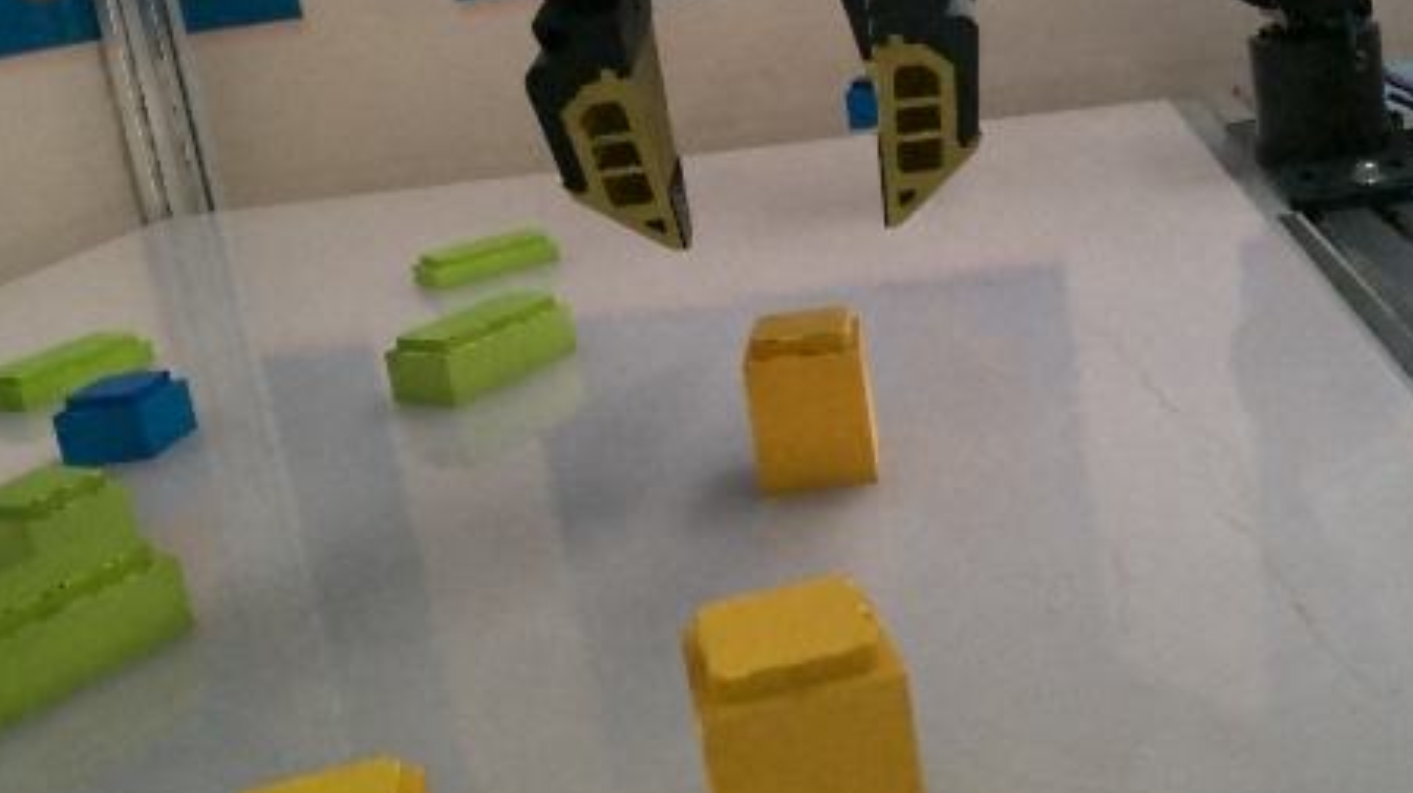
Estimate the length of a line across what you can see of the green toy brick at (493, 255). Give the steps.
Real size ~ 6.8 cm
Opposite edges: (415, 276), (553, 241)
Apparent size = sqrt((553 - 415)**2 + (276 - 241)**2) = 142 px
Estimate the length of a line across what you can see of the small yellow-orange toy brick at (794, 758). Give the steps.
Real size ~ 3.2 cm
Opposite edges: (704, 774), (915, 738)
Apparent size = sqrt((915 - 704)**2 + (774 - 738)**2) = 214 px
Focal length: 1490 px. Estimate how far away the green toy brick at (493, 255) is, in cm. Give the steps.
Distance = focal length * real size / apparent size = 1490 * 6.8 / 142 = 71.4 cm
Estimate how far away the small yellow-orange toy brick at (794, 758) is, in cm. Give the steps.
Distance = focal length * real size / apparent size = 1490 * 3.2 / 214 = 22.3 cm
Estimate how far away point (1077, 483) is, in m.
0.387
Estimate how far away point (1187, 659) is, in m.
0.295
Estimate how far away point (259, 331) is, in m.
0.680
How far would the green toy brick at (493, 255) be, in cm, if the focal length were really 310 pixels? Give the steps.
Distance = focal length * real size / apparent size = 310 * 6.8 / 142 = 14.8 cm
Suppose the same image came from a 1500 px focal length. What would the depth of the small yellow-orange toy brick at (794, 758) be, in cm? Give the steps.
Distance = focal length * real size / apparent size = 1500 * 3.2 / 214 = 22.4 cm
